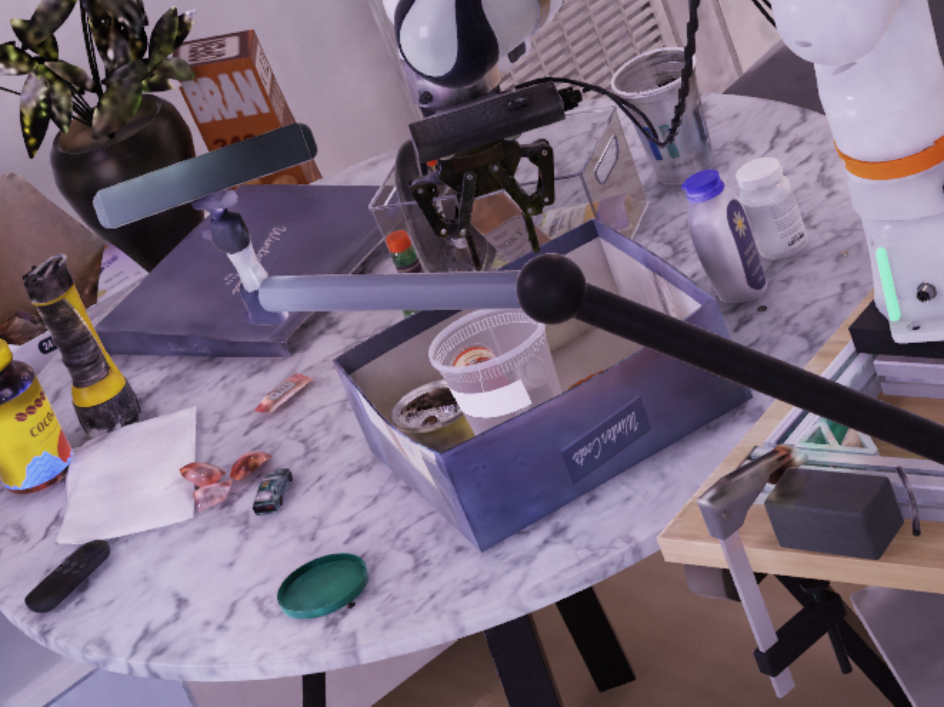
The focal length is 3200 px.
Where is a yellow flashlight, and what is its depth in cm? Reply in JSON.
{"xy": [106, 402], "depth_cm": 343.9}
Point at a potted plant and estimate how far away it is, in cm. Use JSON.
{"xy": [137, 134], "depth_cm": 385.4}
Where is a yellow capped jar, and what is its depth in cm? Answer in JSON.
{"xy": [24, 452], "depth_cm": 338.4}
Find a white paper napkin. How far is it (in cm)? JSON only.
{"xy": [130, 492], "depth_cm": 333.1}
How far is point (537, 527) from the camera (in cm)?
300.1
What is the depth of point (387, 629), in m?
2.940
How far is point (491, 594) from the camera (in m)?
2.929
